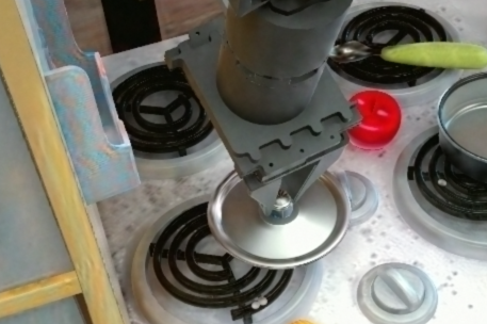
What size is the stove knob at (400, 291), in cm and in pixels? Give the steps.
Actual size ≈ 3.5 cm
Edge pixels: (372, 284), (423, 297)
Size in the image = sqrt((423 - 372)^2 + (297 - 284)^2) = 53 px
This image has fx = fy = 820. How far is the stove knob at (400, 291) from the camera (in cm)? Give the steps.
Depth = focal length * actual size / size in the image = 820 * 3.5 / 53 = 54.2 cm
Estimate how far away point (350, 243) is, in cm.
59.5
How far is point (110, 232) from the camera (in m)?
0.621
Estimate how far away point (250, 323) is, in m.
0.549
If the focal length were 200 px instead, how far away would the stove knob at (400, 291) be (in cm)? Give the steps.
Depth = focal length * actual size / size in the image = 200 * 3.5 / 53 = 13.2 cm
